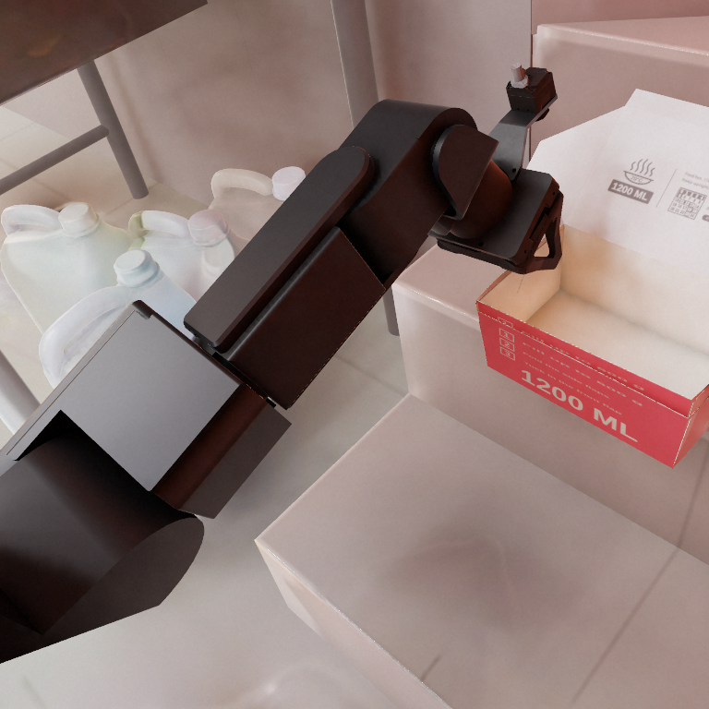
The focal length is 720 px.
how far between the spot at (76, 123) and the spot at (258, 177)
Use cm. Digits only.
=> 98.4
Guess how far the spot at (62, 410) is from the lens. Use cm. Digits only.
=> 40.7
Which is closer: the spot at (258, 177), the spot at (230, 96)?
=> spot at (258, 177)
What's the depth to the spot at (17, 106)? Use cm. Digits only.
=> 198.5
What is the direct line distance between the spot at (17, 106) and the spot at (62, 410)? Use cm. Digits only.
=> 189.5
What's the distance to the spot at (76, 123) from the camera position? Use cm. Digits only.
=> 175.4
